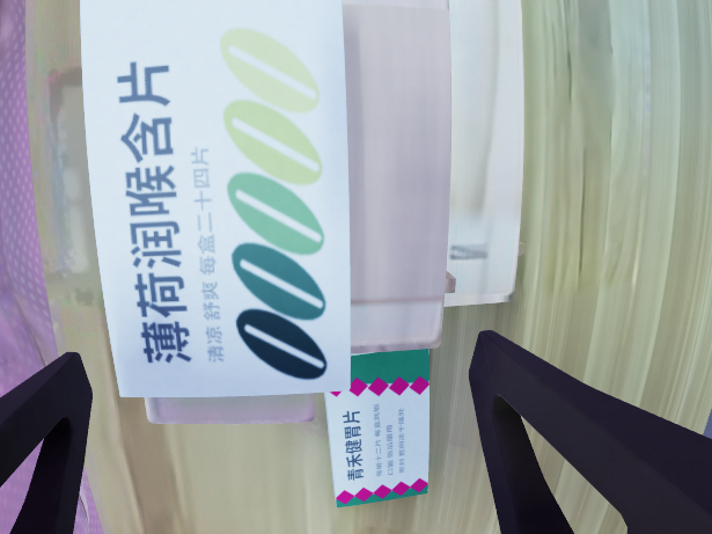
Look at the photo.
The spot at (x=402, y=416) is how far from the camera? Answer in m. The picture puts the spot at (x=402, y=416) at a depth of 0.371 m.
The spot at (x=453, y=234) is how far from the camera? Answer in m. The picture puts the spot at (x=453, y=234) at a depth of 0.314 m.
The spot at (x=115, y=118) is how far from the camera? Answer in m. The picture puts the spot at (x=115, y=118) at a depth of 0.138 m.
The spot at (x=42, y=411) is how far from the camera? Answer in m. The picture puts the spot at (x=42, y=411) at a depth of 0.083 m.
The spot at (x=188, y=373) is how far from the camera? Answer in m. The picture puts the spot at (x=188, y=373) at a depth of 0.164 m.
